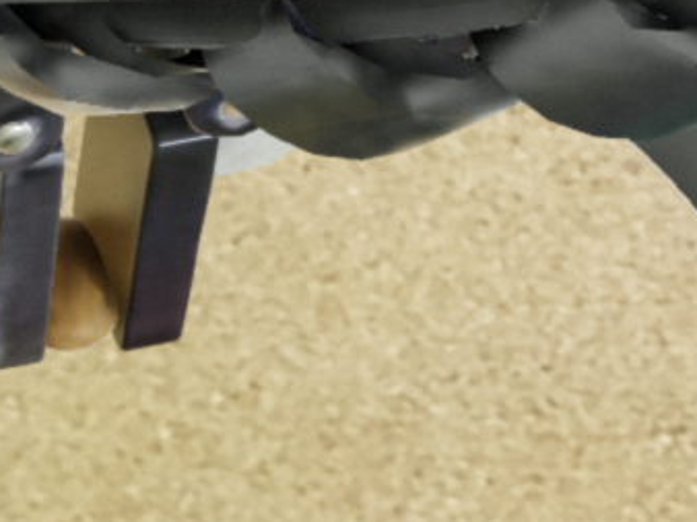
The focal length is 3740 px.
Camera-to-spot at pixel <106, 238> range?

approximately 418 millimetres

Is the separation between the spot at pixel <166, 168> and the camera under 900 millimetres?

yes

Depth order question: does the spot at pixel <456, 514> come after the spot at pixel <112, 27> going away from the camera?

yes

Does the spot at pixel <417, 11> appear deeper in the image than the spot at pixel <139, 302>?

no

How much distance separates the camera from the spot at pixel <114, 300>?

approximately 418 millimetres

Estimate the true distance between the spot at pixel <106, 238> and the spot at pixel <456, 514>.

approximately 106 millimetres

